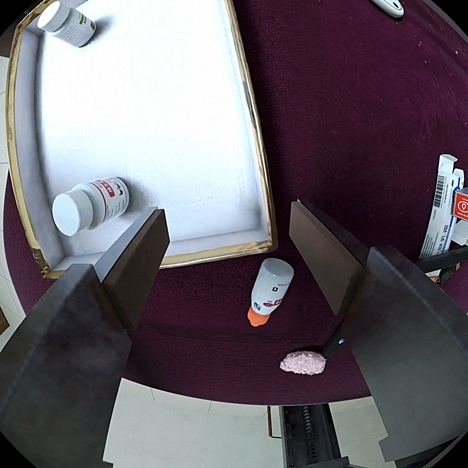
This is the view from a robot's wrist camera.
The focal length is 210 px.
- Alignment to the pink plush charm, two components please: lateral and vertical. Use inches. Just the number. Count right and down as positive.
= [3.6, 7.5]
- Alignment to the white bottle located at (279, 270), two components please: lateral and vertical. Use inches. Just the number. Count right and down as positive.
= [1.6, 2.5]
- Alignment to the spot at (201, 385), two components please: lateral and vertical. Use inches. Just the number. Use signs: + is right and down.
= [-1.8, 11.7]
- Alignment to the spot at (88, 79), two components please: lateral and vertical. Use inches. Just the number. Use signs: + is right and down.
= [-5.1, -4.2]
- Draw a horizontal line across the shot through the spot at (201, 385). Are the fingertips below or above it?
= above
